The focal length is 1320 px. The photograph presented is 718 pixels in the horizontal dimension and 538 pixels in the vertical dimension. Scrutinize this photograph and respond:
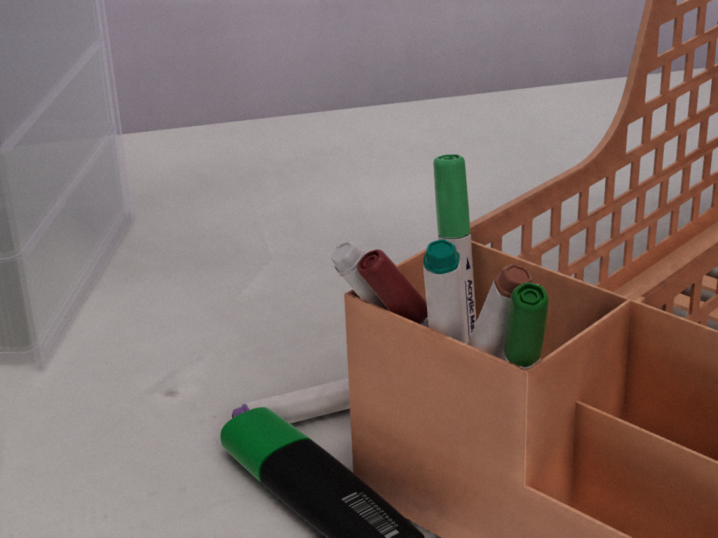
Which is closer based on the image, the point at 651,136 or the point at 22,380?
the point at 22,380

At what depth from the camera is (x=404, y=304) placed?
0.470 metres

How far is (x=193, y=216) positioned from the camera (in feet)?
2.482

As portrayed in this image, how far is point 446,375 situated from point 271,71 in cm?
47.7

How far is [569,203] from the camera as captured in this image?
0.751 m

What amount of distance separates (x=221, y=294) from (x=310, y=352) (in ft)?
0.249

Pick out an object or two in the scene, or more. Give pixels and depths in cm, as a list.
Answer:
- black marker (291, 471): 51.2 cm
- white pen (448, 324): 45.6 cm

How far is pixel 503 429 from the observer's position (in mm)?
452

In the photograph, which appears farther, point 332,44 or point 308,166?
point 332,44

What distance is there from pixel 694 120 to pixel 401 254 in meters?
0.167

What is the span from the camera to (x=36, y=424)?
57.8cm

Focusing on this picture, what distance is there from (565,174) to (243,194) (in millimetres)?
264

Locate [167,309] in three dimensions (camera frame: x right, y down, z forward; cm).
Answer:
(-9.6, 2.1, 66.2)

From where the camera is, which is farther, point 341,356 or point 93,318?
point 93,318

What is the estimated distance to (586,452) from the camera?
47.0 cm

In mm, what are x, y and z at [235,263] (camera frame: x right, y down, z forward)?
(-66, -3, 704)

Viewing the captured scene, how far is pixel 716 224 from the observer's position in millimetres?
694

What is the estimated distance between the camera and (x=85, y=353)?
629 mm
